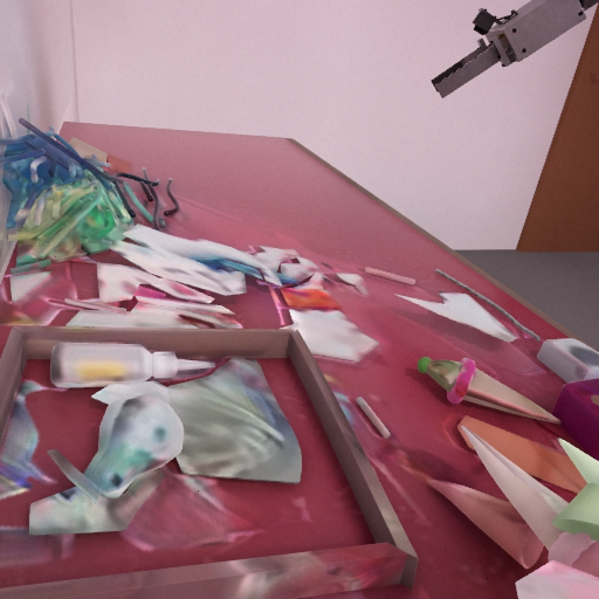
If you stretched a string from pixel <530, 557> straight to pixel <126, 331>, how long would it be? I need it in centimetres. Reply in plain English. I get 31.5 cm.
what's the real distance pixel <103, 448> to pixel <463, 381>
I need it in centimetres. Reply in plain English. About 26.2 cm.
Between pixel <84, 233> and pixel <530, 557>, what's closest to the camera? Reply in plain English. It looks like pixel <530, 557> is nearer.
does pixel <126, 331> exceed 30 cm in distance from the camera Yes
Pick the farther one: pixel <463, 381> or pixel <103, 448>. Reply in plain English. Pixel <463, 381> is the more distant one.
Would you say pixel <255, 479> lies more than 70 cm from where the camera is? No
Compute the depth of pixel <103, 465> in camera coordinates. I need it in centimetres. Reply in plain English. 28.8 cm from the camera.
